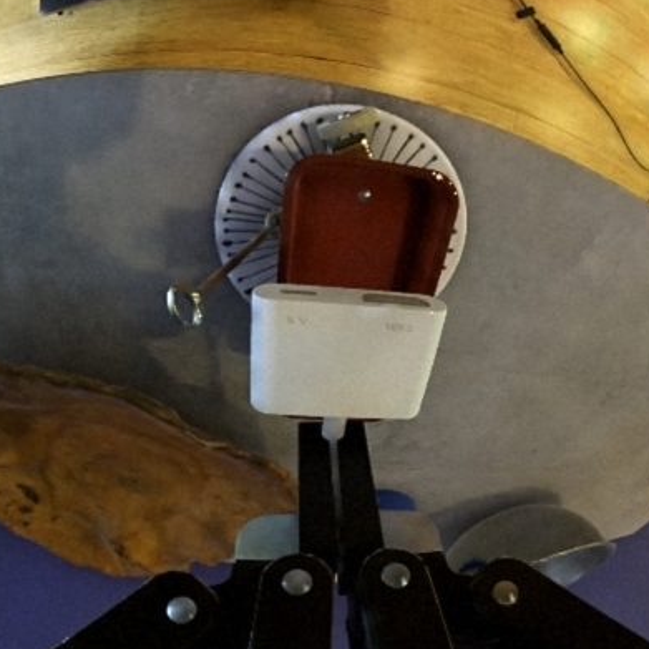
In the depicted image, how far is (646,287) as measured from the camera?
0.587 feet

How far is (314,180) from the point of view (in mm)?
114

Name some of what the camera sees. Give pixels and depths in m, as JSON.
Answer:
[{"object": "red toy wagon", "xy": [365, 209], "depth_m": 0.120}, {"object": "brown wooden slab", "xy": [92, 473], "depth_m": 0.247}, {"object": "white adapter", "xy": [346, 344], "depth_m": 0.072}]

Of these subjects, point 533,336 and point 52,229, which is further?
point 533,336

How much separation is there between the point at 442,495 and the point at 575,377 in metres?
0.145

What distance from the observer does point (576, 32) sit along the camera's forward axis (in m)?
0.640

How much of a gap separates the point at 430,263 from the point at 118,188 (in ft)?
0.420

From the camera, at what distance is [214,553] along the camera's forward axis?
0.843 ft

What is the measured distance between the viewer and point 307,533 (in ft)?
0.205

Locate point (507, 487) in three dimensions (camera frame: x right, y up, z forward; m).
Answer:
(0.161, -0.139, 0.291)

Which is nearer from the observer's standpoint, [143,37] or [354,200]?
[354,200]

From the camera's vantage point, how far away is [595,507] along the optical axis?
351 millimetres

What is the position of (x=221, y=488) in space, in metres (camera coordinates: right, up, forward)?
(-0.068, -0.109, 0.235)

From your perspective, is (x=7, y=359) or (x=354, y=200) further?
(x=7, y=359)

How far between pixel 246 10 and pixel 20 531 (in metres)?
0.965

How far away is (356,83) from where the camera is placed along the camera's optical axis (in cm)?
75.0

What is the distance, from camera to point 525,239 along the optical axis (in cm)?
16.3

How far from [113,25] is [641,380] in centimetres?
108.5
